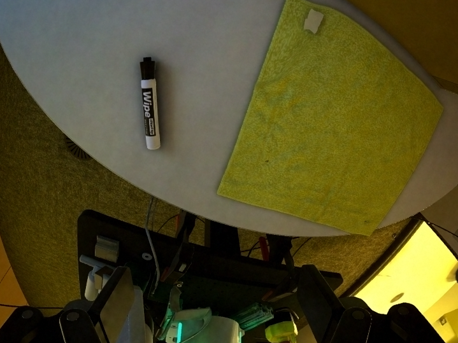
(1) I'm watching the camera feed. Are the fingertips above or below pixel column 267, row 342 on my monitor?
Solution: above
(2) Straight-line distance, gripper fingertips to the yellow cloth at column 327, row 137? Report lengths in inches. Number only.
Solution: 10.7
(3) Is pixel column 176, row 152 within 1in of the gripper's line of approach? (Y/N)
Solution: N
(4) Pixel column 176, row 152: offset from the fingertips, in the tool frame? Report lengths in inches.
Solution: 2.1 left, 1.8 up, 8.6 forward
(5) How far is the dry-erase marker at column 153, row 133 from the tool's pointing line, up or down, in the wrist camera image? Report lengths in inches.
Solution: 2.9 up
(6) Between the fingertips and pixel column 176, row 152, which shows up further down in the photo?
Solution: the fingertips
